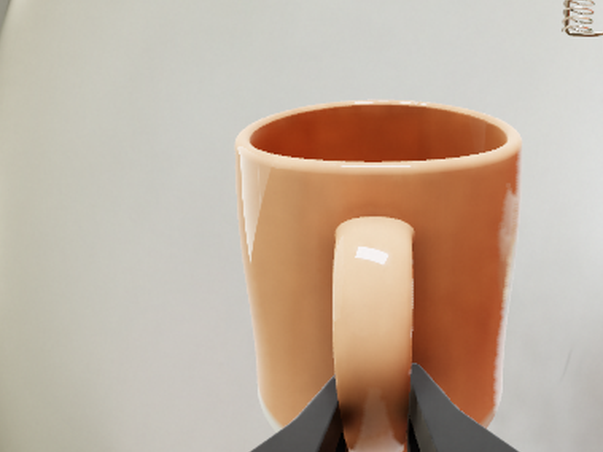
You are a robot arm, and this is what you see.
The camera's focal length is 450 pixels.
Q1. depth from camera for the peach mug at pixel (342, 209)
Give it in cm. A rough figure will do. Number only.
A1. 10

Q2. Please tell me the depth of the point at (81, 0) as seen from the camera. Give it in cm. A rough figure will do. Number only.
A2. 97

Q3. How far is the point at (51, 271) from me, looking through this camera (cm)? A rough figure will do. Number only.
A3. 97

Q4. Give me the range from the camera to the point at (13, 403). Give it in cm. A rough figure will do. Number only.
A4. 119

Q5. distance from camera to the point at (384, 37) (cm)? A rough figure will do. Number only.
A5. 55

